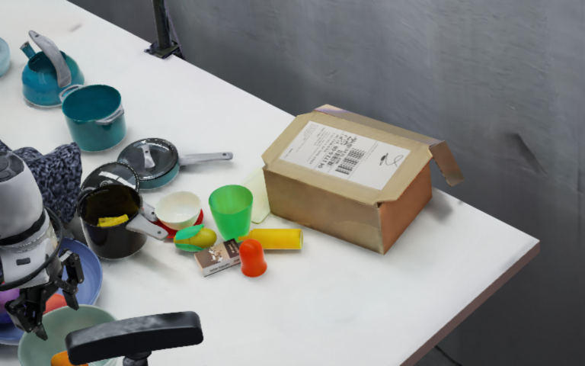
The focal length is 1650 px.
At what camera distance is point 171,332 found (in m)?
2.103

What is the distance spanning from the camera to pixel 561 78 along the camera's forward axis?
2900 mm

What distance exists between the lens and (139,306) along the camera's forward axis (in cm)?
277.8

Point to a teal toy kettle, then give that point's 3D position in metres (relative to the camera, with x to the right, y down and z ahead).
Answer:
[43, 88], at (-0.481, -0.181, 3.190)

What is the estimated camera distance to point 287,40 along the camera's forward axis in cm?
343.4

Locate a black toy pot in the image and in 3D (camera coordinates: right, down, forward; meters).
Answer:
(104, 246), at (-0.323, 0.109, 2.842)

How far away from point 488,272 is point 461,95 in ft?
1.521

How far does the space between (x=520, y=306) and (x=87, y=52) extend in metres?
1.019

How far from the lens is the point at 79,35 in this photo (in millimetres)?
3392

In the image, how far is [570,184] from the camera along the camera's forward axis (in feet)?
10.001

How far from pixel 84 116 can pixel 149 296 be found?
51.0cm

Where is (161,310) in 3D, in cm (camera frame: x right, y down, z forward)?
(-21.9, 21.3, 276.4)

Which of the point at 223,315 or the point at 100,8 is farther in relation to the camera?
the point at 100,8

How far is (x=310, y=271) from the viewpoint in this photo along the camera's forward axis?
279.0 centimetres

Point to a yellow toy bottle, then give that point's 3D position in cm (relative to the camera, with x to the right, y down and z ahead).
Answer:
[267, 239], at (-4.2, 9.5, 282.0)

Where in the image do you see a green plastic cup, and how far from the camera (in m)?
[226, 205], 2.878 m

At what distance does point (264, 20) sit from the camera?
343.7 cm

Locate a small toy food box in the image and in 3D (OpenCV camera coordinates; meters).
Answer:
[212,257], at (-0.136, 0.126, 2.817)

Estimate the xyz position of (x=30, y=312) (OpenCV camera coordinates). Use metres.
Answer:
(-0.406, 0.200, 2.568)

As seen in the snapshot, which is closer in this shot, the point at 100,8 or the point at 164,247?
the point at 164,247

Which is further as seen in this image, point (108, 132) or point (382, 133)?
point (108, 132)

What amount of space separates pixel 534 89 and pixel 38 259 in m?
1.006

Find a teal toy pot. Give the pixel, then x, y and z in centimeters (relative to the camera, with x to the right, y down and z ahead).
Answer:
(84, 105), at (-39.5, -14.7, 314.5)
